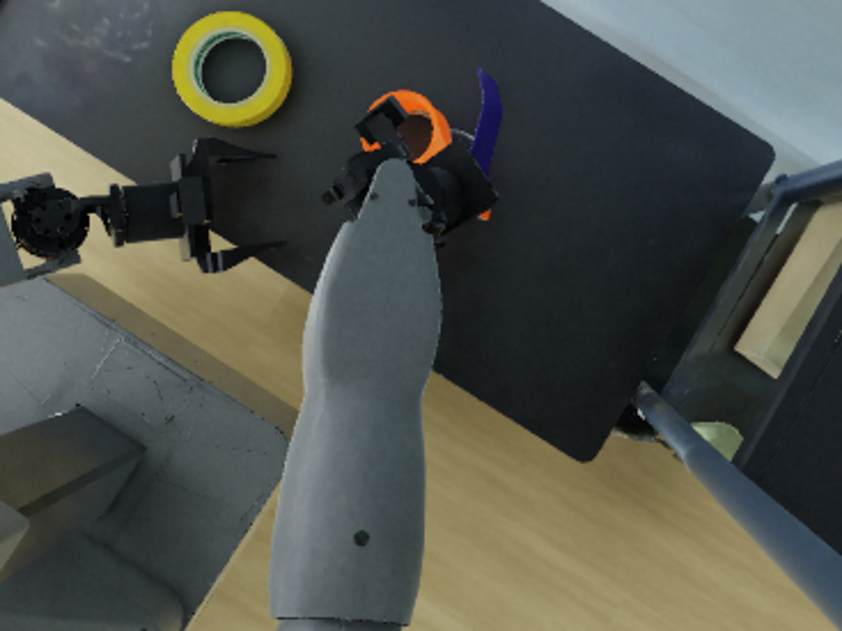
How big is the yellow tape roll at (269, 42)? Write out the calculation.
Real span ≈ 12.3 cm
Opposite edges: (172, 68), (290, 68)
Apparent span = 290 - 172 = 118 px
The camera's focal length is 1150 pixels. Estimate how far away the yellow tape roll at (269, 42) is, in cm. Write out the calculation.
Depth = focal length × real span / apparent span = 1150 × 12.3 / 118 = 119.9 cm
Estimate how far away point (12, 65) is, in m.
1.228
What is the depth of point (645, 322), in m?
1.226
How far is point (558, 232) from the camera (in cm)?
123.1
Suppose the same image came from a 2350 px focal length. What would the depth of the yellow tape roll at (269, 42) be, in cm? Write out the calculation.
Depth = focal length × real span / apparent span = 2350 × 12.3 / 118 = 245.0 cm
